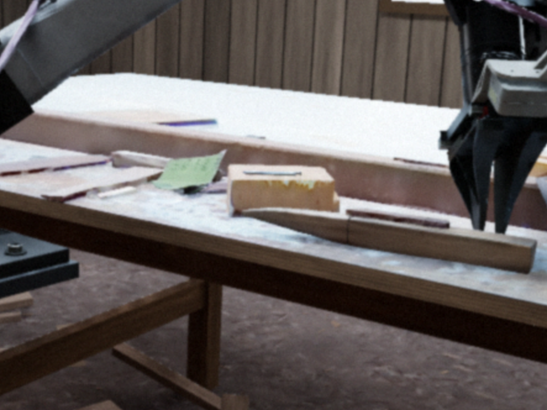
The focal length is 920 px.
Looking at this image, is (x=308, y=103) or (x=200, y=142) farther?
(x=308, y=103)

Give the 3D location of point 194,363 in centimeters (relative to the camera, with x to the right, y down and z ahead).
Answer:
(-19.7, 39.6, 230.3)

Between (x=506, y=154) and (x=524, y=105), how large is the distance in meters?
0.113

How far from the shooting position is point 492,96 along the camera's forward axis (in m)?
0.736

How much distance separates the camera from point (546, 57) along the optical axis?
72.5 cm

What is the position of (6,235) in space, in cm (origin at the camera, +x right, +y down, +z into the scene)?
(-20.7, 2.3, 71.4)

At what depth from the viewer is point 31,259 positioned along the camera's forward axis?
25.96 inches

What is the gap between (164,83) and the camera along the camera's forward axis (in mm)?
2209

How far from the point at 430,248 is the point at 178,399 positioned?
5.161ft

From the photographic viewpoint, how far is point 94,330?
191.7 centimetres

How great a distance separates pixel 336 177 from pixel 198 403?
1.253 meters

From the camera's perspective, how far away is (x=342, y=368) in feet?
8.243

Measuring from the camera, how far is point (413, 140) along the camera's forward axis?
149.3cm

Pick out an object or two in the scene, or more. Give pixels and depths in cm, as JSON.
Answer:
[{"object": "long reddish-brown wood scrap", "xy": [61, 166], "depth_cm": 109.2}, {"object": "reddish-brown wood strip", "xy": [425, 220], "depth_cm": 79.8}, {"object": "green sheet", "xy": [183, 167], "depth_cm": 107.2}]

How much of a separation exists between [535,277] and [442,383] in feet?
5.769

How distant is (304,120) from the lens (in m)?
1.666

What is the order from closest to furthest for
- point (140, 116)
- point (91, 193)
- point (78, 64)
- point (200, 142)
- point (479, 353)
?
1. point (78, 64)
2. point (91, 193)
3. point (200, 142)
4. point (140, 116)
5. point (479, 353)

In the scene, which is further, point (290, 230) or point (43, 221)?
point (43, 221)
